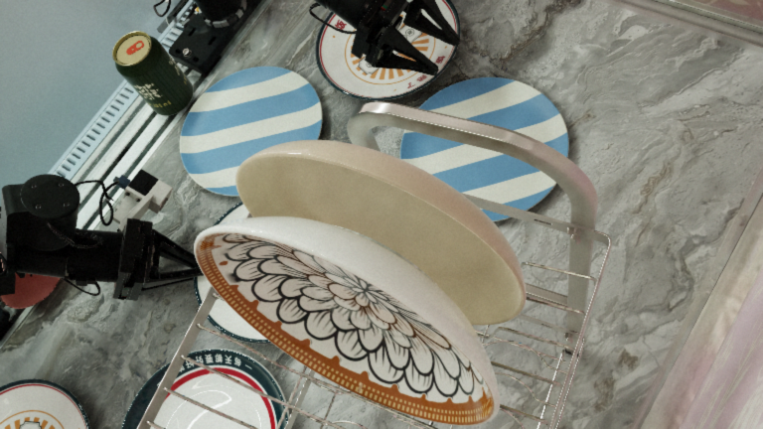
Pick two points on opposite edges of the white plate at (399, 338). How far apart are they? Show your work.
Physical span ≈ 17.6 cm
Opposite edges: (210, 227), (499, 395)
Apparent span = √((499 − 210)² + (395 − 227)²) = 334 px
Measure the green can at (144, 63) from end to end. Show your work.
Physical span ≈ 12.4 cm
Opposite edges: (121, 37), (185, 108)
Apparent span = √((185 − 121)² + (108 − 37)²) = 96 px
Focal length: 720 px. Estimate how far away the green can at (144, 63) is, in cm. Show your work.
Distance from the camera = focal length × physical span ÷ apparent span = 720 × 12.4 ÷ 96 = 93.0 cm
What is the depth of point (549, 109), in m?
0.87
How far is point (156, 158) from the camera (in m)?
0.99
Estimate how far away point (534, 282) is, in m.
0.80
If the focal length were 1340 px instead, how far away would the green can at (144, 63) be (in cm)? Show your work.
Distance from the camera = focal length × physical span ÷ apparent span = 1340 × 12.4 ÷ 96 = 173.1 cm
